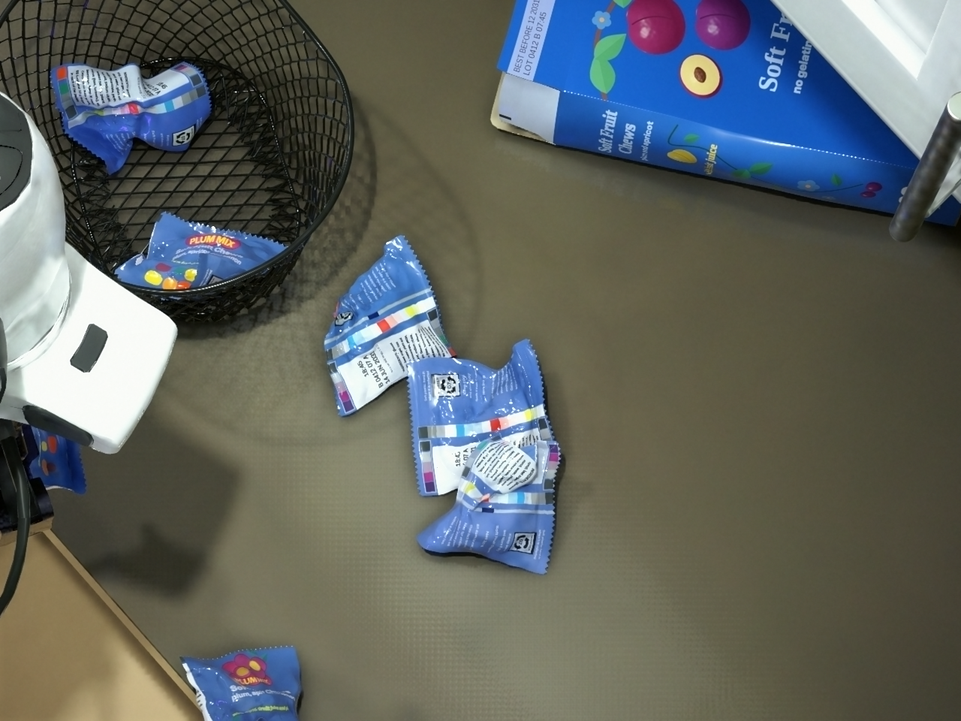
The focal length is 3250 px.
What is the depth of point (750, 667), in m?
1.66
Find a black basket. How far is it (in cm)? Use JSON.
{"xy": [275, 278], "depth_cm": 167.4}
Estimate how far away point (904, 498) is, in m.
1.69
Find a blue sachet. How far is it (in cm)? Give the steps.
Pixel: (391, 334)
Edge pixels: (325, 352), (433, 292)
Size in pixels = √((433 − 325)² + (352 − 292)²) = 124 px
Actual size ≈ 6.5 cm
Depth = focal length × actual size / size in pixels = 3250 × 6.5 / 124 = 170.4 cm
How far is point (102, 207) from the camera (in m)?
1.72
